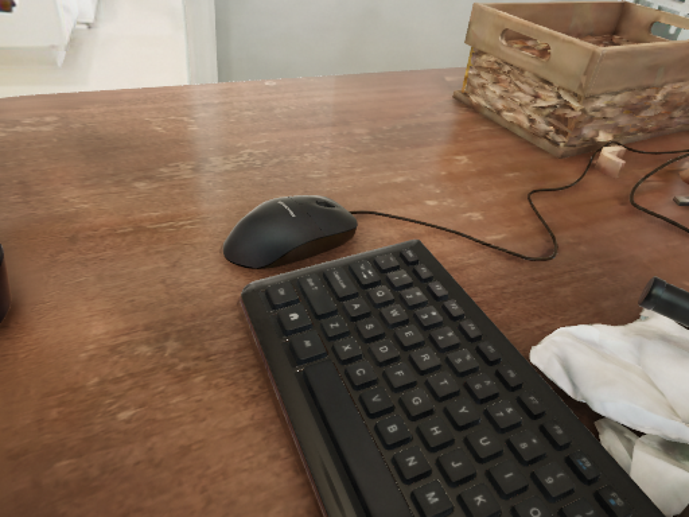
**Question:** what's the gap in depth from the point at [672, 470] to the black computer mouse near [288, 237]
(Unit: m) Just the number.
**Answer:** 0.111

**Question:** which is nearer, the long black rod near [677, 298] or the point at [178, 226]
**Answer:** long black rod near [677, 298]

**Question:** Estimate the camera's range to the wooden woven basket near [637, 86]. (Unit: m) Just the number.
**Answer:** 0.578

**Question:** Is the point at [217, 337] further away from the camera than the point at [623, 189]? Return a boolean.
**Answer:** false

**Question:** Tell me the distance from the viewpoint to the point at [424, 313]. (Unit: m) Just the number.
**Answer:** 0.323

